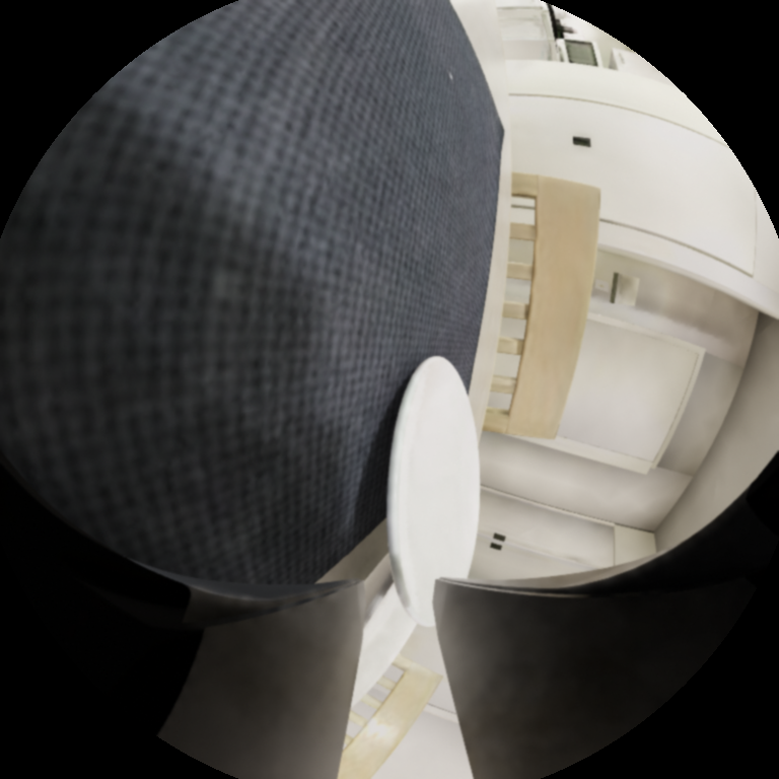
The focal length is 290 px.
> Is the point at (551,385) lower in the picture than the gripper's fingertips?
no
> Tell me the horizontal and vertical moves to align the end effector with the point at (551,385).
26.1 cm right / 1.9 cm up
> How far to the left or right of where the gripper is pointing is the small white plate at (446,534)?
3.0 cm right
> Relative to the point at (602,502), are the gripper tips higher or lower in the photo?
lower
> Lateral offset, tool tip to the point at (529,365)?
22.0 cm right
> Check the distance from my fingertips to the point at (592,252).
approx. 45.0 cm
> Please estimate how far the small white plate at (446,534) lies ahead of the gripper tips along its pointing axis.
approx. 7.6 cm
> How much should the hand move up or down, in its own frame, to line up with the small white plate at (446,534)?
3.5 cm down
